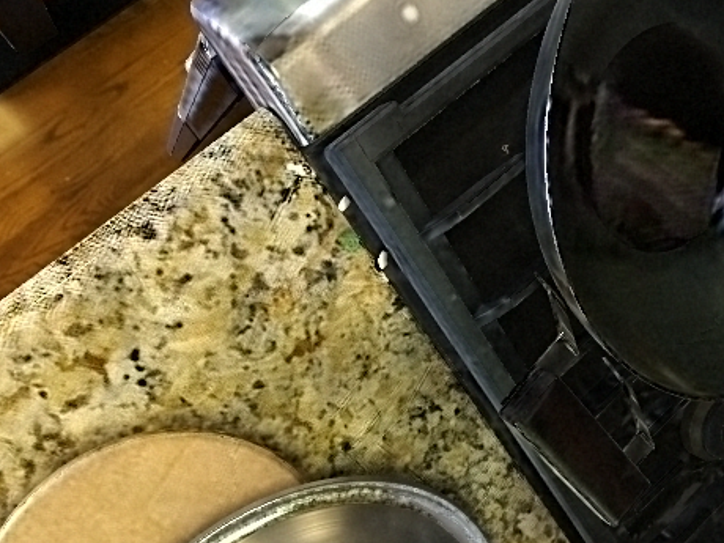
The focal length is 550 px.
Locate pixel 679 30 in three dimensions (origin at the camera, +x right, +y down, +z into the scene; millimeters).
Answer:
(172, -129, 313)

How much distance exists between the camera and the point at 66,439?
10.41 inches

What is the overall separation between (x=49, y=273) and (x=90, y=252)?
0.021 m

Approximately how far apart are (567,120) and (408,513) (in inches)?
9.50

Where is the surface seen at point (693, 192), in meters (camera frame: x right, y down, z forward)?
(0.196, -0.046, 0.331)

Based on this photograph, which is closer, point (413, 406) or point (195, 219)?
point (195, 219)

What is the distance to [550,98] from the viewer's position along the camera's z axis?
218mm

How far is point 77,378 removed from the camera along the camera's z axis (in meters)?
0.263

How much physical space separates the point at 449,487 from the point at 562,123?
22.7 centimetres

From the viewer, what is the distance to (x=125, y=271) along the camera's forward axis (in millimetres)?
265

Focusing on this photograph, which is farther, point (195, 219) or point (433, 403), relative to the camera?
point (433, 403)

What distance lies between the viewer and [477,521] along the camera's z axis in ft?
1.176

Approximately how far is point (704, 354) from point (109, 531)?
0.335 m

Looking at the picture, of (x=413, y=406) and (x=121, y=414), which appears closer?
(x=121, y=414)

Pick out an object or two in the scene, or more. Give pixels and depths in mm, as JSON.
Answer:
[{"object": "pan", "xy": [672, 159], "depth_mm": 322}, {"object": "light brown round board", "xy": [109, 534], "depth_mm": 266}]

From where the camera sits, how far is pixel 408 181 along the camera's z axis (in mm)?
286

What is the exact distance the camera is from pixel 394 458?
33.0cm

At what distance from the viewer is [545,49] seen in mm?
230
